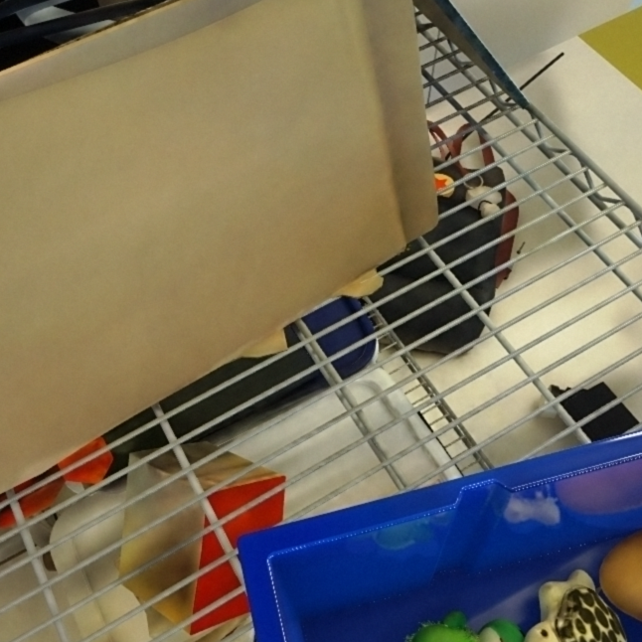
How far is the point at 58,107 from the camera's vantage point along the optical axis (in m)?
0.37

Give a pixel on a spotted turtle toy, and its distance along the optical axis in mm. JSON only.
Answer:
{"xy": [574, 639], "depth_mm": 370}

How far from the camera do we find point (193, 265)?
448 mm

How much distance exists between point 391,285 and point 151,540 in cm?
71.2

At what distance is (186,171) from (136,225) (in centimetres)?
4.2

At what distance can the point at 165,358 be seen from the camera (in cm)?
46.8

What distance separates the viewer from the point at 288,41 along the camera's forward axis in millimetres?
411

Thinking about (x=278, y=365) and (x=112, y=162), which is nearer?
(x=112, y=162)

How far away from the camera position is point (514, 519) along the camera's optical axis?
349 millimetres

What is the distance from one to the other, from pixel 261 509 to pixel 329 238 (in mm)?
257

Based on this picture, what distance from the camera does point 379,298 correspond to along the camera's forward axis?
4.035 feet

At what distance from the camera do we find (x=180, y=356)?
18.60 inches

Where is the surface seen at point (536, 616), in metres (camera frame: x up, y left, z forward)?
(-0.161, -0.117, 0.406)

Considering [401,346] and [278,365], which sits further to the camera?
[401,346]

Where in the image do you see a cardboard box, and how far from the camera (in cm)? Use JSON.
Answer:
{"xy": [48, 318], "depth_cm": 41.6}

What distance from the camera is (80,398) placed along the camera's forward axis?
44.9cm

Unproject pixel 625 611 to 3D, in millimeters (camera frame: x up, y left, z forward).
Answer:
(-152, -159, 394)

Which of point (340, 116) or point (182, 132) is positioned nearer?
point (182, 132)

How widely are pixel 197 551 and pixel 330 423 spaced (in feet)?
0.63
